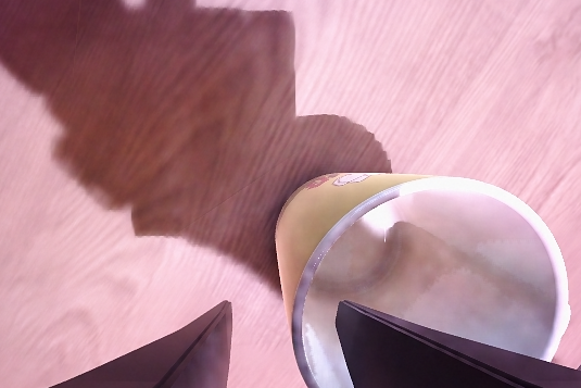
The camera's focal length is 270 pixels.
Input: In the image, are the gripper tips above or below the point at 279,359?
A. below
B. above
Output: B
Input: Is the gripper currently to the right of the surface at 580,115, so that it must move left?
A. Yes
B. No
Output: B
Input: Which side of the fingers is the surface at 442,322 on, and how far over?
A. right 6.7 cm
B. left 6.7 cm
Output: A
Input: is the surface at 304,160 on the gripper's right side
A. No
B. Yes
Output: B
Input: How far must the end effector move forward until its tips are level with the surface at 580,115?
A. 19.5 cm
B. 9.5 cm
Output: B
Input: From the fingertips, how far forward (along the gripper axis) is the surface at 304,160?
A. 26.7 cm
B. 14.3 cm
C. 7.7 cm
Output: C
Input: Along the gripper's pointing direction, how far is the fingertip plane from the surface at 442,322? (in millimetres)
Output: 12 mm
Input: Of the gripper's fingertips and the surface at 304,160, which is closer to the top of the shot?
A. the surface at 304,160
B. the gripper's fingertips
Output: A
